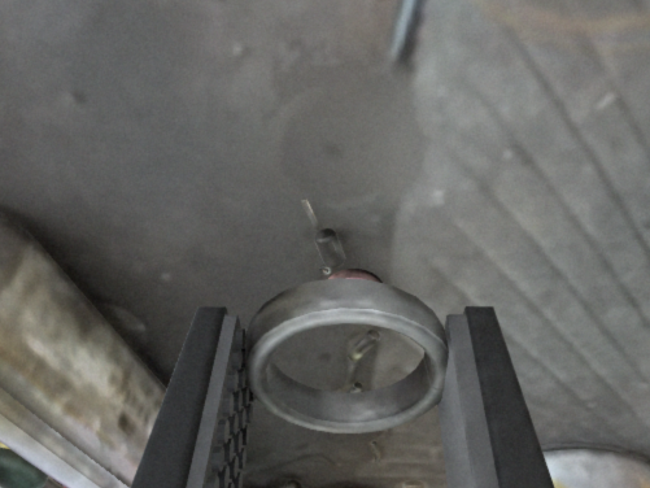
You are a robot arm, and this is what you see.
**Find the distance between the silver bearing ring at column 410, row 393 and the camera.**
The silver bearing ring at column 410, row 393 sits 101 mm from the camera.

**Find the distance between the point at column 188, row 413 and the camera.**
The point at column 188, row 413 sits 79 mm from the camera.

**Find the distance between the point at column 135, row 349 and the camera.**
The point at column 135, row 349 sits 211 mm from the camera.

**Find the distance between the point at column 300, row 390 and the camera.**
The point at column 300, row 390 sits 105 mm from the camera.

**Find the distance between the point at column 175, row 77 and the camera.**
The point at column 175, row 77 sits 143 mm from the camera.

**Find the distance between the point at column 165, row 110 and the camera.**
The point at column 165, row 110 sits 149 mm from the camera.

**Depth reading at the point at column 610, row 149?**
The scene depth at the point at column 610, row 149 is 150 mm.

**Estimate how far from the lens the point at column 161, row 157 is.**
The camera's distance to the point at column 161, row 157 comes out to 158 mm.

